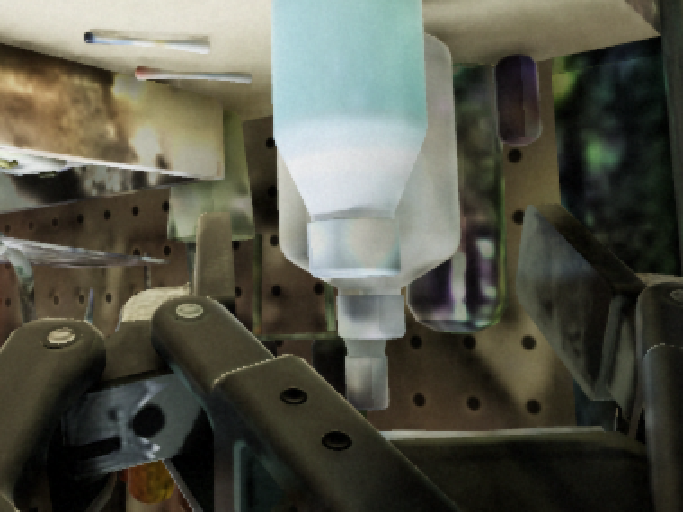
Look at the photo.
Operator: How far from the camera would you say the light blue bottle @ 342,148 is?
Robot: around 20.4 cm
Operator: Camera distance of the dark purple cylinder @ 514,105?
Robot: around 29.4 cm
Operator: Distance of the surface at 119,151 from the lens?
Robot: around 28.7 cm
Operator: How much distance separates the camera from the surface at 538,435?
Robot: around 10.5 cm
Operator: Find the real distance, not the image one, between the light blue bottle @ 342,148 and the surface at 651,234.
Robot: around 13.3 cm
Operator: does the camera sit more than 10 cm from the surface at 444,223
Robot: yes
